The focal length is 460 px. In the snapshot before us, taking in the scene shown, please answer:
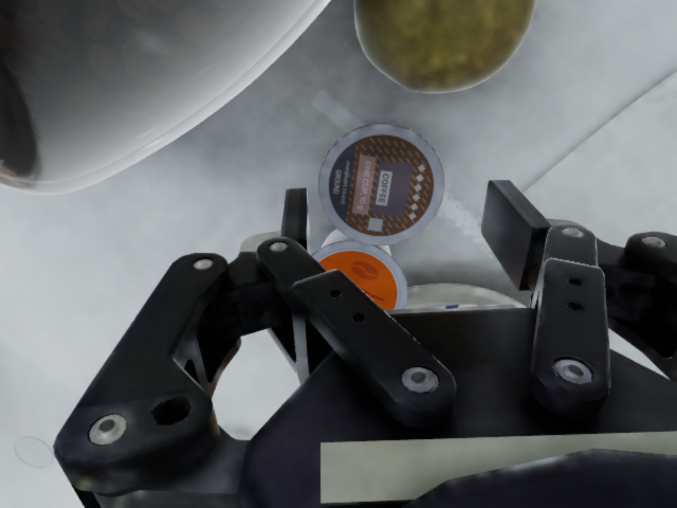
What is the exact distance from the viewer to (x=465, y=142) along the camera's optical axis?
0.730 ft

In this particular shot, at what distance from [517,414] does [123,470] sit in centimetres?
6.3

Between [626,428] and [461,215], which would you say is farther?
[461,215]

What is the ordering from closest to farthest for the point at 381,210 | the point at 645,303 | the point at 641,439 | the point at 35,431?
1. the point at 641,439
2. the point at 645,303
3. the point at 381,210
4. the point at 35,431

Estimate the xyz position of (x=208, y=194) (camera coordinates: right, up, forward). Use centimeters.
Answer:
(-6.8, 3.1, 24.3)

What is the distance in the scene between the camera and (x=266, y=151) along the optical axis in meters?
0.232

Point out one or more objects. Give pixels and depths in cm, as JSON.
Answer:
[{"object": "clear disc", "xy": [42, 455], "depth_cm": 32.2}, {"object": "coffee pod", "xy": [395, 194], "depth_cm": 18.7}]

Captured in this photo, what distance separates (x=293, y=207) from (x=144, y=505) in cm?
9.0

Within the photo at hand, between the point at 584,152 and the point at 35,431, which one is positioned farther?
the point at 35,431

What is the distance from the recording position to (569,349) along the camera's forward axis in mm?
80

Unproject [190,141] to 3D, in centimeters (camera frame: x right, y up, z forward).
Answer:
(-7.4, 5.7, 23.3)

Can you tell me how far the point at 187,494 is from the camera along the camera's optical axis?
0.241ft

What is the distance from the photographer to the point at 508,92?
213 millimetres

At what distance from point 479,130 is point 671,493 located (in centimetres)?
20.2

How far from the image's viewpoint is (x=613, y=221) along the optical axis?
230mm

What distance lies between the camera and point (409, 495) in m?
0.062

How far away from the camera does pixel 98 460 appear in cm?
6.9

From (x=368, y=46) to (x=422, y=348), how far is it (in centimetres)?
13.3
